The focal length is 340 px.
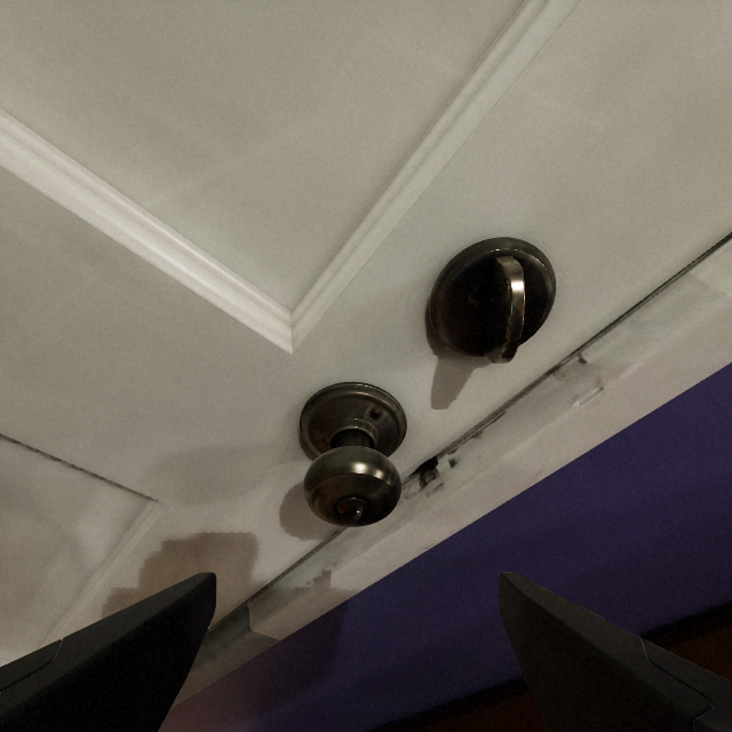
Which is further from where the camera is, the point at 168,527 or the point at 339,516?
the point at 168,527

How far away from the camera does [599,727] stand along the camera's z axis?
0.055 metres

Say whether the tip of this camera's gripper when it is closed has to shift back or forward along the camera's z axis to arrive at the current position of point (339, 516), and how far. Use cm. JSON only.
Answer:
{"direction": "forward", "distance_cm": 8.4}

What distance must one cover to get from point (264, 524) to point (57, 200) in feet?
0.808

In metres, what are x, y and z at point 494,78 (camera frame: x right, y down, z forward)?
(0.051, -0.114, 0.135)

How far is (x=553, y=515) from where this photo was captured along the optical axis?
0.268 m

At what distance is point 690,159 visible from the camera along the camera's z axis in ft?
0.471

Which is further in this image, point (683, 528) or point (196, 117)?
point (683, 528)

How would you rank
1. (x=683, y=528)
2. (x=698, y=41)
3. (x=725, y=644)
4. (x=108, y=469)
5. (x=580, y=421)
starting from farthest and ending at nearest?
(x=725, y=644) > (x=683, y=528) > (x=108, y=469) > (x=580, y=421) > (x=698, y=41)

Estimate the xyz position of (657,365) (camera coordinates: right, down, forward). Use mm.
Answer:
(148, 0, 174)

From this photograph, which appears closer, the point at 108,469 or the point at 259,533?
the point at 108,469

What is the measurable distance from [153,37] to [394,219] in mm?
119

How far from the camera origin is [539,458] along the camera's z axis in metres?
0.208

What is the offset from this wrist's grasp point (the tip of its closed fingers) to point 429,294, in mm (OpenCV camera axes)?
(35, -98, 84)

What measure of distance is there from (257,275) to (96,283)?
0.080m

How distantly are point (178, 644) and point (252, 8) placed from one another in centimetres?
20.8

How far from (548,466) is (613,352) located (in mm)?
78

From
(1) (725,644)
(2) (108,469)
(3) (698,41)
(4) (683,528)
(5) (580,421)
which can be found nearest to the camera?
(3) (698,41)

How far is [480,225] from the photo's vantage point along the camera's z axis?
6.23 inches

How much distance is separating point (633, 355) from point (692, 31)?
0.420 feet

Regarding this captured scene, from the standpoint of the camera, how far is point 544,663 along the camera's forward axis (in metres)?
0.069

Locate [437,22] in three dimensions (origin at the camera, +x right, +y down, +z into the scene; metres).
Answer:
(0.028, -0.135, 0.134)

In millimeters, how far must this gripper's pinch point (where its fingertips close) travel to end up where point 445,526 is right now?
173

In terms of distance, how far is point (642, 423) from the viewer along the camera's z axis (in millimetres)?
219

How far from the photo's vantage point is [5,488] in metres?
0.283

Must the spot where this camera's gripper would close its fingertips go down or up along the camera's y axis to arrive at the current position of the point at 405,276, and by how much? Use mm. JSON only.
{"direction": "up", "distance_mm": 106}

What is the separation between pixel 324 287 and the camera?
18.5 cm
